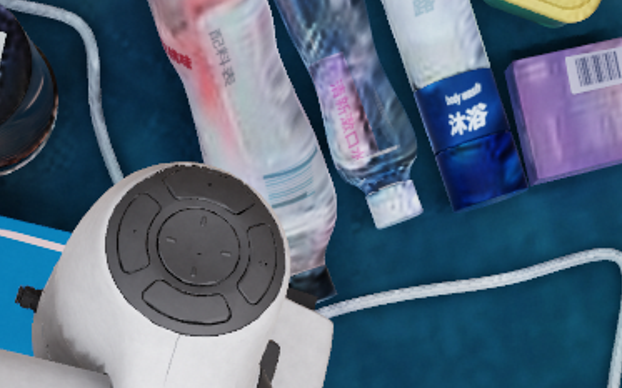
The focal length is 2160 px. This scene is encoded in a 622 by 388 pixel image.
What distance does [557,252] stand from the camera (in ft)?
4.179

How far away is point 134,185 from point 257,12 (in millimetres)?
426

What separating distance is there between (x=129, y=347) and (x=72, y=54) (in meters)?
0.502

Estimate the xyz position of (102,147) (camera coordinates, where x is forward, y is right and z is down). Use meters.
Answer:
(1.265, -0.122, -0.027)

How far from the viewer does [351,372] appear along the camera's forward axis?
1.263 metres

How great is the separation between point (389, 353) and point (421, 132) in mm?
132

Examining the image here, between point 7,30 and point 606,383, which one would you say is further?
point 606,383

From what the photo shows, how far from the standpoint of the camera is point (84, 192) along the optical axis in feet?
4.163

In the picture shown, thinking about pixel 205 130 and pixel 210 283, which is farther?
pixel 205 130

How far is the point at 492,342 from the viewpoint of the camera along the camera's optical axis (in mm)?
1267

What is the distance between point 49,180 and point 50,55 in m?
0.074

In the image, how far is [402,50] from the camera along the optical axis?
4.113ft

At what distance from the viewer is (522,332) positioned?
126.8 centimetres

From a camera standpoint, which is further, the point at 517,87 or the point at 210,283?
the point at 517,87

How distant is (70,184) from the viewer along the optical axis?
126.9 centimetres

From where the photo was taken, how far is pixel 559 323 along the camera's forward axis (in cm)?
127.0

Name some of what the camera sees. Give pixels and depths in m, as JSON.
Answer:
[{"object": "purple box", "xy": [584, 124], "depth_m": 1.245}, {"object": "clear bottle", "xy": [367, 107], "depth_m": 1.233}]

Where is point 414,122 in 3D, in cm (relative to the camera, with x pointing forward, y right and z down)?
(127.9, 6.1, -4.2)
